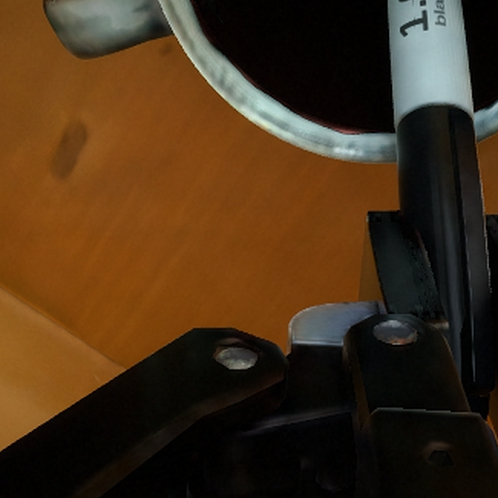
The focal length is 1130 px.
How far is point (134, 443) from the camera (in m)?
0.11
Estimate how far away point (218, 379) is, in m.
0.12
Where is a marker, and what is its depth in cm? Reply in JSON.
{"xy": [412, 8], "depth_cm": 17.8}
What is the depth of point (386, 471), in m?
0.10
